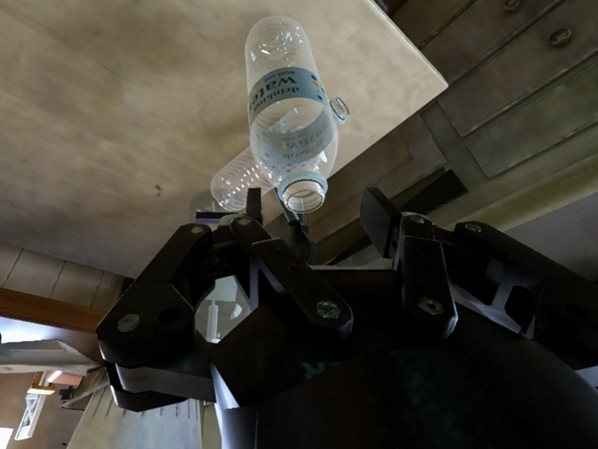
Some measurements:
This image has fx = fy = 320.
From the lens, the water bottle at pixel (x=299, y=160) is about 19.2 centimetres away.
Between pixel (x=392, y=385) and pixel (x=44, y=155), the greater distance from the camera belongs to pixel (x=44, y=155).
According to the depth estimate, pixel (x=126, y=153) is 38.4 centimetres from the camera.
